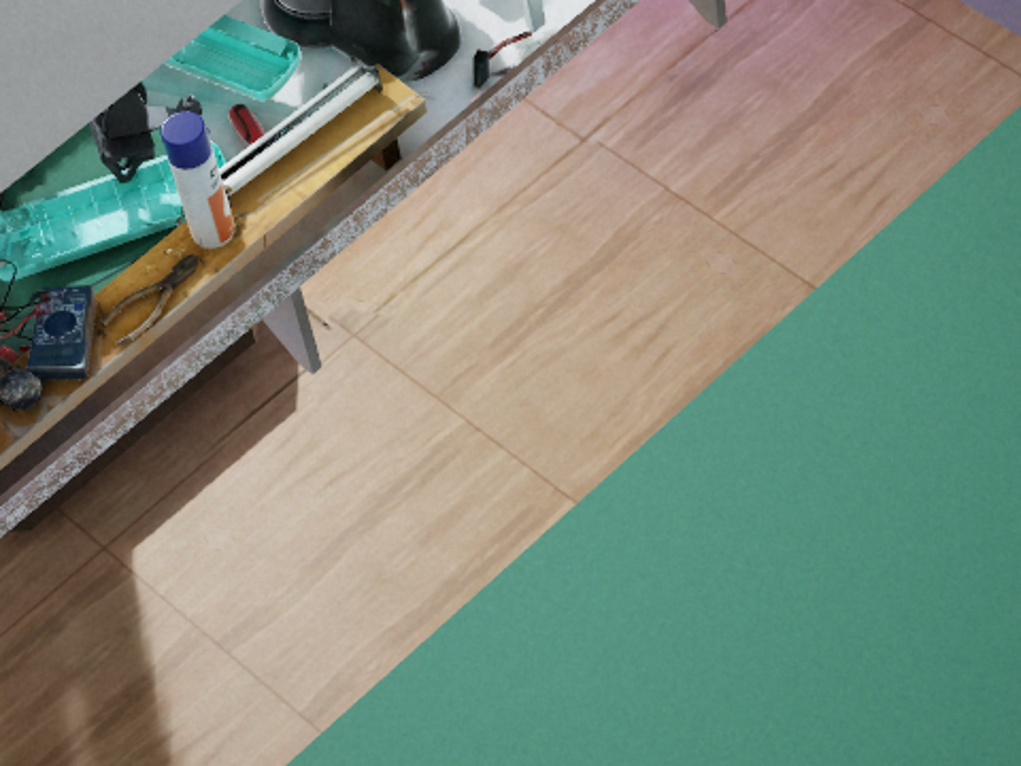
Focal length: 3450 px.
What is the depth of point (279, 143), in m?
4.413
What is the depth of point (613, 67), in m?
5.848
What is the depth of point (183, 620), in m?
5.312
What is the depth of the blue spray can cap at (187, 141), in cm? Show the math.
True size ≈ 7.1 cm
Edges: (178, 112), (196, 167)
Size in the image = √((196 − 178)² + (167 − 112)²) = 58 px
Distance from the camera = focal length × true size / size in the image = 3450 × 7.1 / 58 = 422.3 cm
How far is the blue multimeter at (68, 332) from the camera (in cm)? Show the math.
True size ≈ 7.4 cm
Edges: (34, 331), (93, 334)
Size in the image = √((93 − 34)² + (334 − 331)²) = 59 px
Distance from the camera = focal length × true size / size in the image = 3450 × 7.4 / 59 = 432.7 cm
